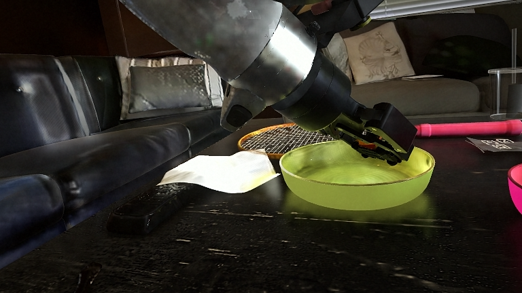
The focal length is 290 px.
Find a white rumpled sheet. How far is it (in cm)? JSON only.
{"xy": [253, 162], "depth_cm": 48.7}
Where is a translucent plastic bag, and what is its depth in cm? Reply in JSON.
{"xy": [490, 145], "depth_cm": 44.9}
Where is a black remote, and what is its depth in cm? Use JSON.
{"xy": [151, 205], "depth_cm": 33.1}
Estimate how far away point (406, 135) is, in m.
0.294
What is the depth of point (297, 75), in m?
0.259
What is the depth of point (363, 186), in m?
0.280
